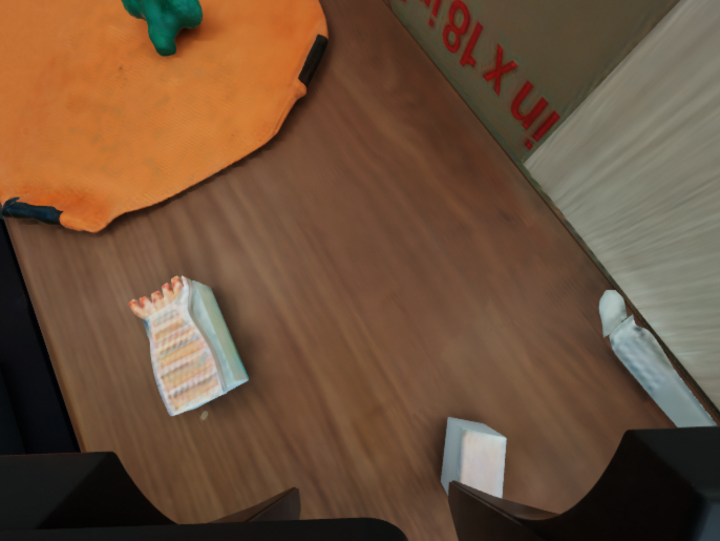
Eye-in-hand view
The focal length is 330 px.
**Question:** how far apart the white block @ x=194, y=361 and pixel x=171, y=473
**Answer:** 7.4 centimeters or so.

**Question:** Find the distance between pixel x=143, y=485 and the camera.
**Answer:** It's about 19.2 centimeters away.

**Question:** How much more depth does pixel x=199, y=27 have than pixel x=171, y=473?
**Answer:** My estimate is 8.2 centimeters.

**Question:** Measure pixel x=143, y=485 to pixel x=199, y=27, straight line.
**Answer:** About 33.5 centimeters.

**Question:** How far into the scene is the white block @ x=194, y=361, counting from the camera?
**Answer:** About 18.0 centimeters.

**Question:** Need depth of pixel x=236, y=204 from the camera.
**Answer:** 23.6 centimeters.

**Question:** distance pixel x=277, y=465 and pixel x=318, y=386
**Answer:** It comes to 5.0 centimeters.

